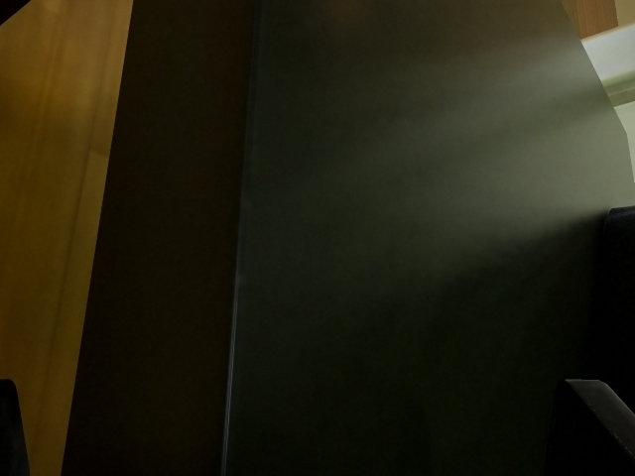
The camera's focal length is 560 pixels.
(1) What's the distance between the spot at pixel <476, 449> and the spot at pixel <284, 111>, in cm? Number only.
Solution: 11.6
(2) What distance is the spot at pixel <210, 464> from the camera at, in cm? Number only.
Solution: 9.3
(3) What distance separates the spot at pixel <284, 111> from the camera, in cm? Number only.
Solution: 11.9
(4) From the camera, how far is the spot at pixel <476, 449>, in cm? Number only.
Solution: 16.9
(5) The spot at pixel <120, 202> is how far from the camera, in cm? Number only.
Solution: 13.1
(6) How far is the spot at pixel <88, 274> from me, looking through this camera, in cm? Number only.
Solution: 55.9
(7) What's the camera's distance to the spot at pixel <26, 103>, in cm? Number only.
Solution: 53.7
